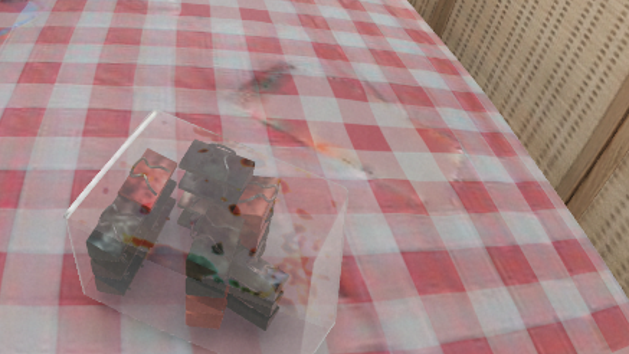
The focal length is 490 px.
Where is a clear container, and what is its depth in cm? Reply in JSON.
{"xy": [236, 255], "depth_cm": 17.9}
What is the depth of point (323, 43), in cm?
45.2
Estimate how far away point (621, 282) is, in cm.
63.0
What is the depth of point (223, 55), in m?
0.39
